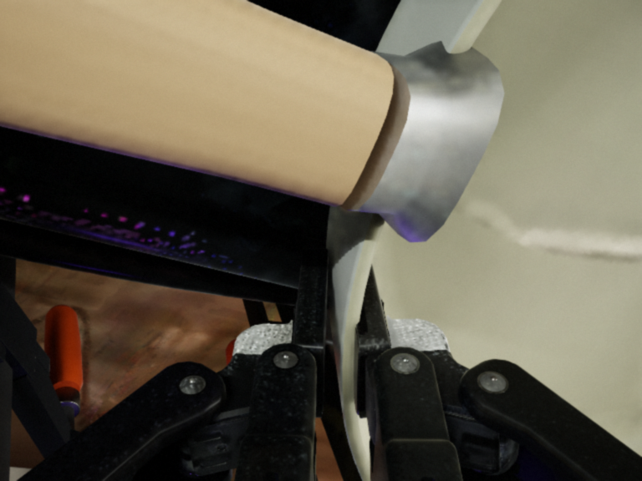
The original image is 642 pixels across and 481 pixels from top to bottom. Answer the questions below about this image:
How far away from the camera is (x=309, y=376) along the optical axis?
0.13 m

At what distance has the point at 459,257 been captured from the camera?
0.22m

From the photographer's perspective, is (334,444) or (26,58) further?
(334,444)

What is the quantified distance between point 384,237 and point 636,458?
0.10 m

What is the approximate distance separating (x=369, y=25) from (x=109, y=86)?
14.5 centimetres

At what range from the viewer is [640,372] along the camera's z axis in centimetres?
27.9

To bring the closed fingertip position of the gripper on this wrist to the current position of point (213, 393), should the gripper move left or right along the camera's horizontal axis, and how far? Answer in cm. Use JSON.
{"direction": "left", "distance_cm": 2.3}

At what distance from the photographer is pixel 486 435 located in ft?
0.43

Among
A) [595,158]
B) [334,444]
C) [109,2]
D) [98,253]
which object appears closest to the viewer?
[109,2]

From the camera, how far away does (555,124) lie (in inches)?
7.88

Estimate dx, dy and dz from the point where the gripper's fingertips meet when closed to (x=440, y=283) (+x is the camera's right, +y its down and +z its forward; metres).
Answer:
(0.034, 0.003, 0.042)

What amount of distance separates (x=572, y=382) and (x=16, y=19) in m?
0.24

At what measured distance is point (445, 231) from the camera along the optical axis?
211 millimetres

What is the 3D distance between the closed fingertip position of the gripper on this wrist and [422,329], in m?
0.04

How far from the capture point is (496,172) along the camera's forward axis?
0.669 feet

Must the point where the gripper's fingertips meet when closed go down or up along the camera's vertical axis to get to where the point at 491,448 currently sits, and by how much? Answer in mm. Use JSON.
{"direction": "down", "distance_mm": 29}

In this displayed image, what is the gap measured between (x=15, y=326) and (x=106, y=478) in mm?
305

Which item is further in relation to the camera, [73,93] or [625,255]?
[625,255]

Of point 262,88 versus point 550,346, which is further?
point 550,346

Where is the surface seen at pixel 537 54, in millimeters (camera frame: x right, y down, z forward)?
(57, -49, 186)

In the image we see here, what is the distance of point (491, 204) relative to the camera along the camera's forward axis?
210 mm

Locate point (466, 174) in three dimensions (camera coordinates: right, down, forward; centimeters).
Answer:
(2.5, -1.1, 11.9)

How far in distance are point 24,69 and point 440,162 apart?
6.4cm

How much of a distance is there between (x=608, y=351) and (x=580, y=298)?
36 millimetres

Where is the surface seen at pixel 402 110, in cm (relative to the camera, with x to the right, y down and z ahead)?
(1.3, -2.0, 10.9)

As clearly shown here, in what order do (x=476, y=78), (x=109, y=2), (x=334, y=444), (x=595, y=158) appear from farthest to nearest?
1. (x=334, y=444)
2. (x=595, y=158)
3. (x=476, y=78)
4. (x=109, y=2)

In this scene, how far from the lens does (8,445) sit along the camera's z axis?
1.105ft
